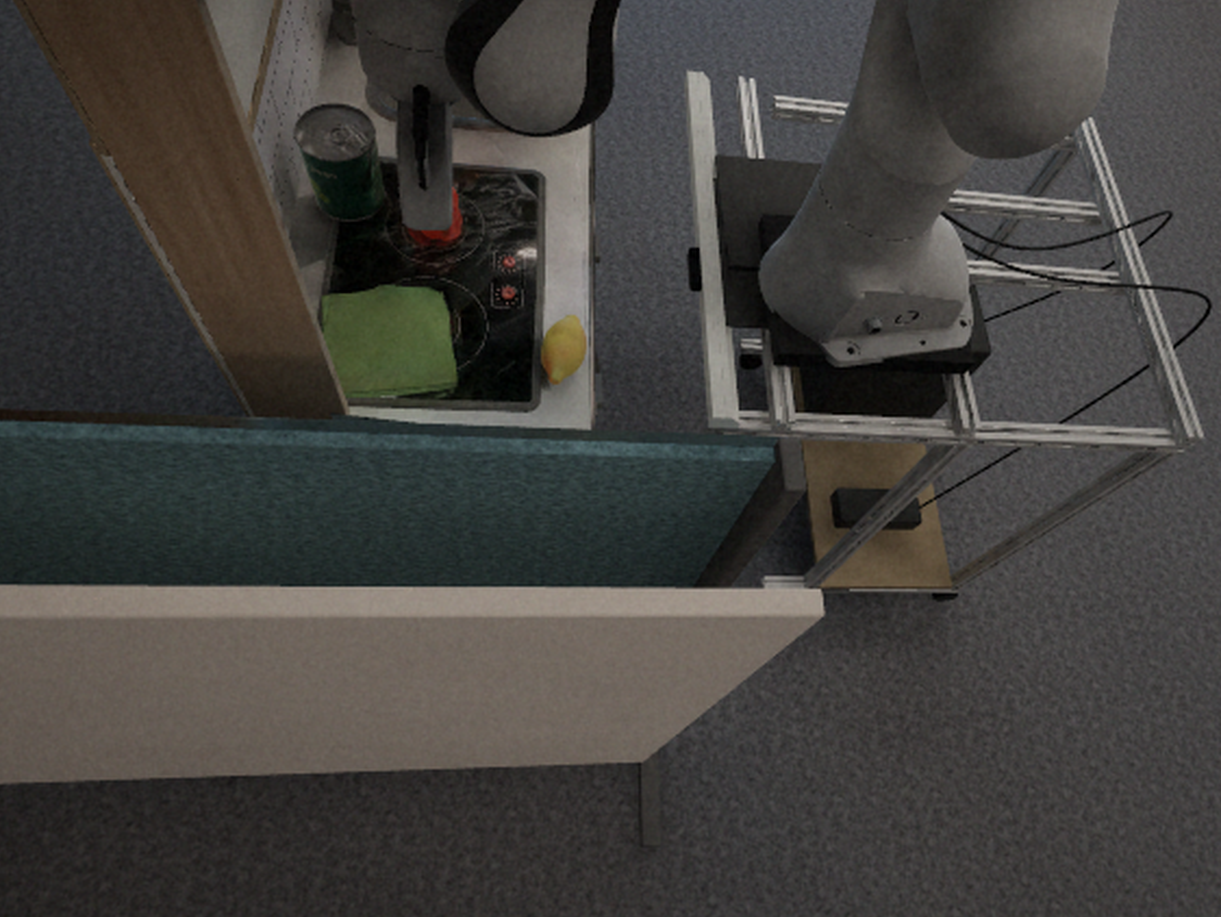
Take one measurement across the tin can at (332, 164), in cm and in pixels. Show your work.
Actual size: about 6.5 cm
Edges: (307, 173), (377, 150)
Size in the image = sqrt((377 - 307)^2 + (173 - 150)^2) = 74 px
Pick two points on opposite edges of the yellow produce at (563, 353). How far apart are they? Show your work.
Actual size: about 5.6 cm
Edges: (563, 317), (563, 377)
Size in the image = 377 - 317 = 60 px
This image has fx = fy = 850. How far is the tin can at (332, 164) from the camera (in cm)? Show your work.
Distance = focal length * actual size / size in the image = 850 * 6.5 / 74 = 74.7 cm
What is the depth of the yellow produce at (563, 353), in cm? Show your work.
Distance = focal length * actual size / size in the image = 850 * 5.6 / 60 = 79.3 cm
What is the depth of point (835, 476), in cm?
142.0
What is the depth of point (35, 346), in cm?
136.2
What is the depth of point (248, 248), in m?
0.516
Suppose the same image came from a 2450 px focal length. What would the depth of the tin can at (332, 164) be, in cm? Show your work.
Distance = focal length * actual size / size in the image = 2450 * 6.5 / 74 = 215.2 cm
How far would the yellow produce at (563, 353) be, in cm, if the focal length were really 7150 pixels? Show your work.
Distance = focal length * actual size / size in the image = 7150 * 5.6 / 60 = 667.3 cm
